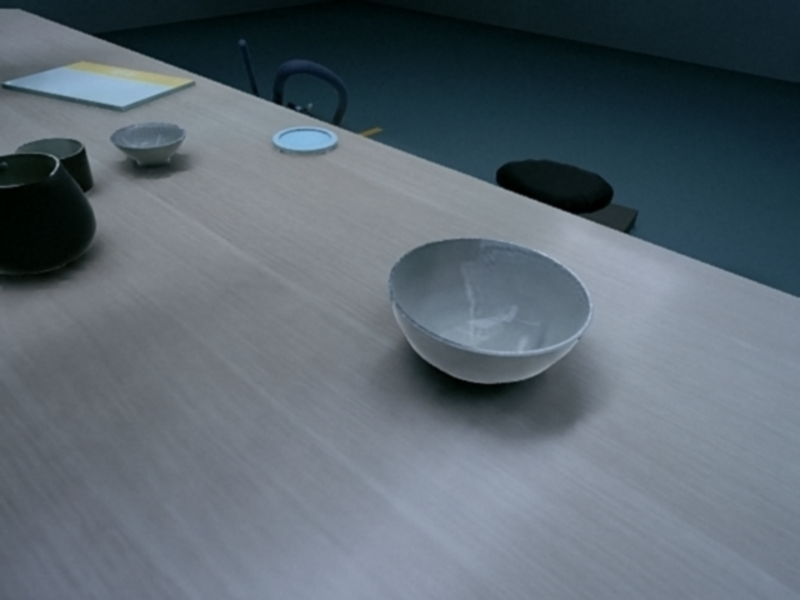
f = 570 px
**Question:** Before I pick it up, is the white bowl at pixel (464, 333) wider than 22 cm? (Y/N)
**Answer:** N

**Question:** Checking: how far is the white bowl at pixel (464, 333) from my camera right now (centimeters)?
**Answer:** 38.9 cm

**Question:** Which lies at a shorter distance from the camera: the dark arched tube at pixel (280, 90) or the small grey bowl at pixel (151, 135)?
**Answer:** The small grey bowl

